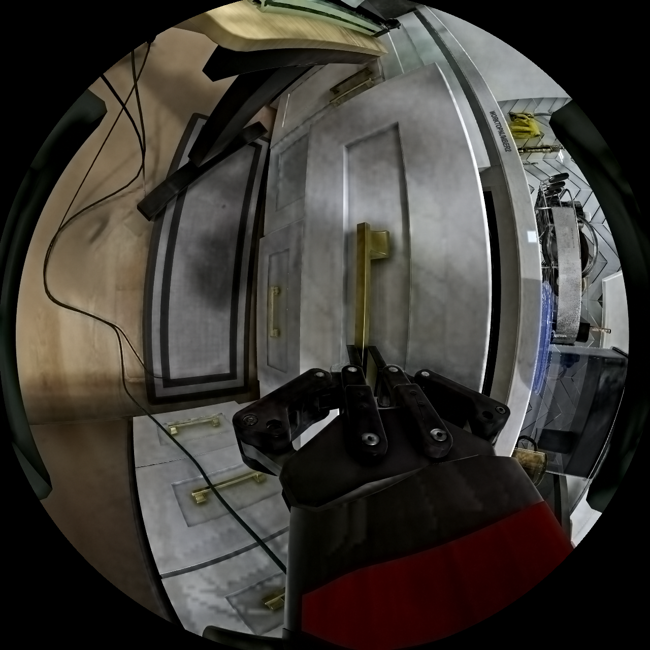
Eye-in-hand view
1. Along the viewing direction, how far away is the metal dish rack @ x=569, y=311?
Approximately 29.1 centimetres
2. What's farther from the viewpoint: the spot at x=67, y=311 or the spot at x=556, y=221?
The spot at x=67, y=311
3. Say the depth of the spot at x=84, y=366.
Approximately 46.1 centimetres
